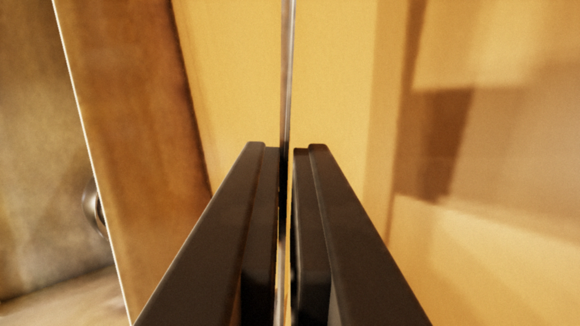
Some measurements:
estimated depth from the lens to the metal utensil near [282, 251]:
7.2 centimeters.
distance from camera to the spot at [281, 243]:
7.2 centimeters.
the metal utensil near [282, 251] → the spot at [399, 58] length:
5.4 centimeters.
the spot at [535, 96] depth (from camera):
6.2 centimeters.
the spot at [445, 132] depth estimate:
7.7 centimeters.
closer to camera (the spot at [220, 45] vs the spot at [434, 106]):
The spot at [434, 106].
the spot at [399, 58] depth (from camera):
8.2 centimeters.
